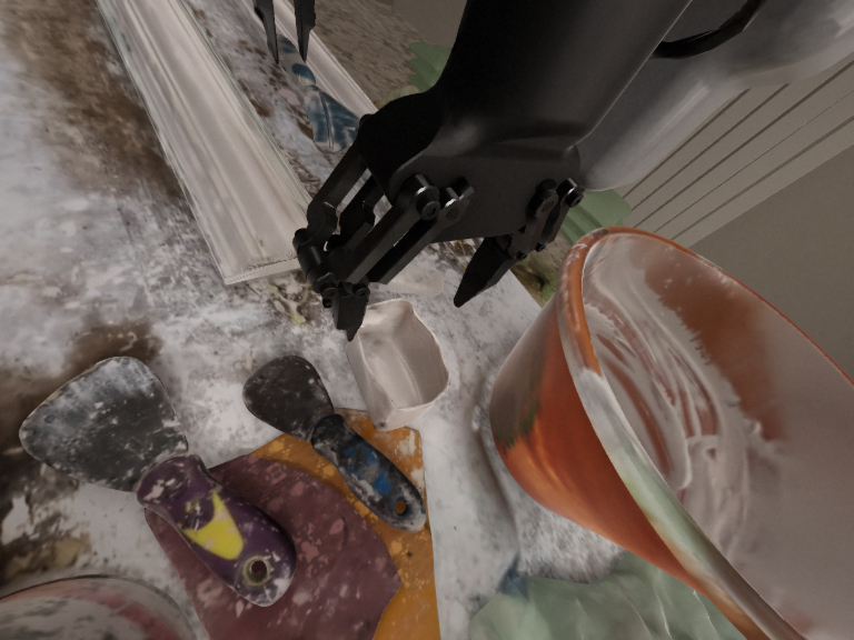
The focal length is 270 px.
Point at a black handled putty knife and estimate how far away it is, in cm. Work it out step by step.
Position in the image: (280, 406)
Opposite edges: (257, 368), (425, 506)
Span in the image = √((425 - 257)² + (506 - 368)²) = 217 px
Real span ≈ 18.5 cm
Depth = focal length · real span / span in the image = 270 · 18.5 / 217 = 23.0 cm
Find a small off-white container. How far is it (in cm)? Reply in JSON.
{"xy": [397, 385], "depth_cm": 27.9}
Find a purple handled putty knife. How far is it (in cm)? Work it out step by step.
Position in the image: (132, 439)
Opposite edges: (57, 389), (295, 548)
Span in the image = √((295 - 57)² + (548 - 389)²) = 286 px
Real span ≈ 19.8 cm
Depth = focal length · real span / span in the image = 270 · 19.8 / 286 = 18.7 cm
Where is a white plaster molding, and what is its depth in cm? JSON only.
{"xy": [185, 112], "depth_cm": 33.0}
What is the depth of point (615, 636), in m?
0.21
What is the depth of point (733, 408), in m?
0.26
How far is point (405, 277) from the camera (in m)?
0.33
